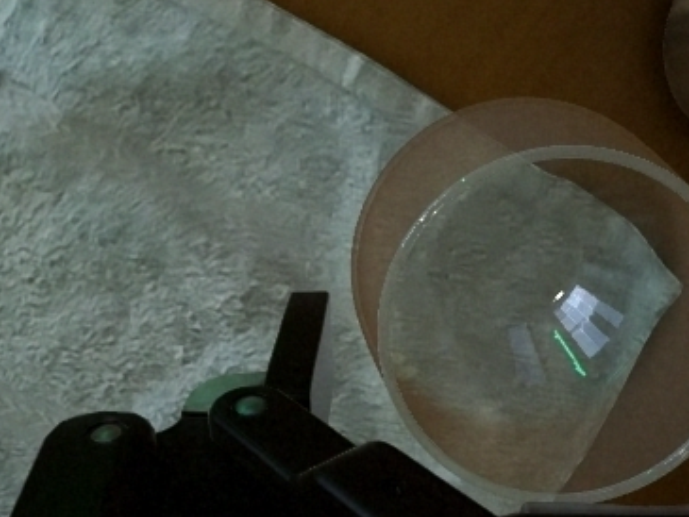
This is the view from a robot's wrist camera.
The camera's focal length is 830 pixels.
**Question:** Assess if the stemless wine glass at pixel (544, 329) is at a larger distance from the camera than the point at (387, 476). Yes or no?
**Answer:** Yes

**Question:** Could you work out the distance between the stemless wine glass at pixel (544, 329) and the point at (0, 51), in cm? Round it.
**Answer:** 19 cm

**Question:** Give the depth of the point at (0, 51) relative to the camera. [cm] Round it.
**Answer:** 26 cm

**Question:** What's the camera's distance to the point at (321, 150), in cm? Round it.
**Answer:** 26 cm

